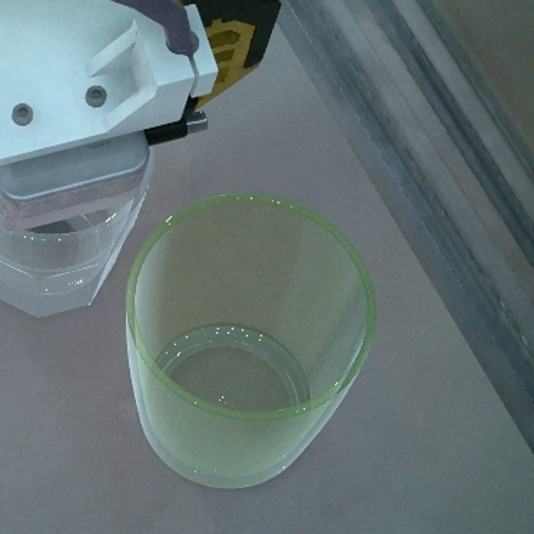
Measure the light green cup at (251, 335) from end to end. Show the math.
Actual span ≈ 9.4 cm
Edge pixels: (251, 193), (251, 484)
Apparent span = 484 - 193 = 291 px
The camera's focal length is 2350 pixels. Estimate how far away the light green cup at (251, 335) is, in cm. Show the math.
Depth = focal length × actual span / apparent span = 2350 × 9.4 / 291 = 75.9 cm
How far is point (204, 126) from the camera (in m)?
0.623
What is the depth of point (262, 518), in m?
0.750
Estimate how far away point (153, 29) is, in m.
0.593
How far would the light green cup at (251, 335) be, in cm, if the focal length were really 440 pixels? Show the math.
Depth = focal length × actual span / apparent span = 440 × 9.4 / 291 = 14.2 cm
